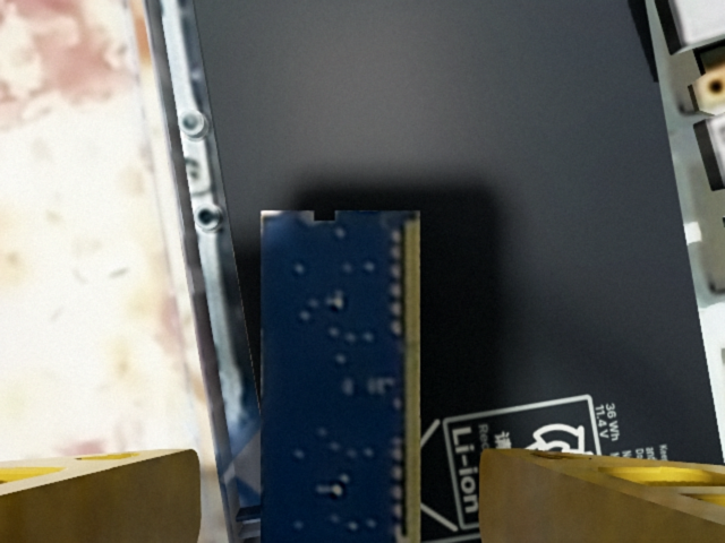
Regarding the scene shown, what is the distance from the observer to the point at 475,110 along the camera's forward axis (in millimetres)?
78

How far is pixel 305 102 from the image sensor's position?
0.08m

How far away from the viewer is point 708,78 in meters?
0.07

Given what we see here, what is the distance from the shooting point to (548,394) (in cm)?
7.8

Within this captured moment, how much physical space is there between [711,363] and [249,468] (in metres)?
0.10

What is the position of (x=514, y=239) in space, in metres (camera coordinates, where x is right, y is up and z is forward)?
(0.029, 0.006, 0.078)

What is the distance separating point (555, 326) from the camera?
0.255 ft

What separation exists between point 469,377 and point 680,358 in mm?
40

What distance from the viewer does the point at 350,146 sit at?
0.256ft

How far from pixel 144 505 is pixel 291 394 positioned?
3.1 centimetres

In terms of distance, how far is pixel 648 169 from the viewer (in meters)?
0.08

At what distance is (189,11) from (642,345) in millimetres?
115

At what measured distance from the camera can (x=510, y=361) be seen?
0.255ft

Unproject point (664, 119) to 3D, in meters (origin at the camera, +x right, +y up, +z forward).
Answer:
(0.058, 0.029, 0.078)
